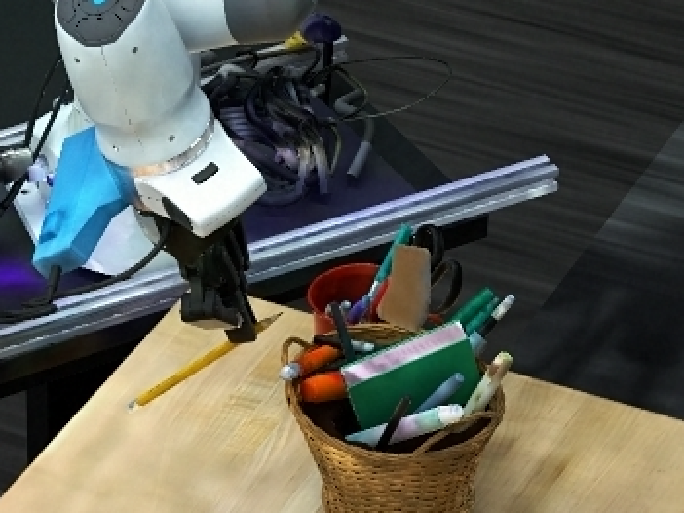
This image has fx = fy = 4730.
Tell me if the brown wicker basket seen at (408, 482) is nearer to the camera than 2m. (Y/N) Answer: N
what's the gap in depth from the point at (402, 295) to the point at (304, 141)
Report lengths in m. Answer: 1.17m
How far from the black scissors seen at (441, 268) is the brown wicker basket seen at (408, 482)? Report lengths in m. Answer: 0.21m
